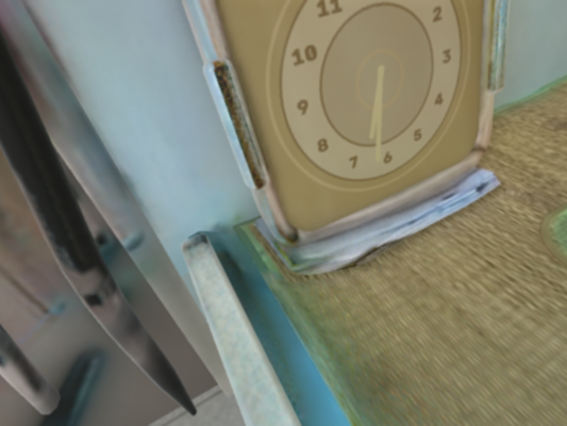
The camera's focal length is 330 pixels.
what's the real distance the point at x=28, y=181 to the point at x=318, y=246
Roughly 26.5 centimetres in a straight line.

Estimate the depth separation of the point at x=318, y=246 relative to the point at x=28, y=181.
The point at x=318, y=246 sits 8.6 centimetres further back.

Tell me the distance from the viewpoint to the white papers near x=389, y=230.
Estimated at 35.9 centimetres.

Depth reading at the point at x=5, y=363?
The depth is 35.2 centimetres.

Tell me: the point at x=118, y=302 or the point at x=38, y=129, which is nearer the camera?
The point at x=38, y=129 is closer to the camera.

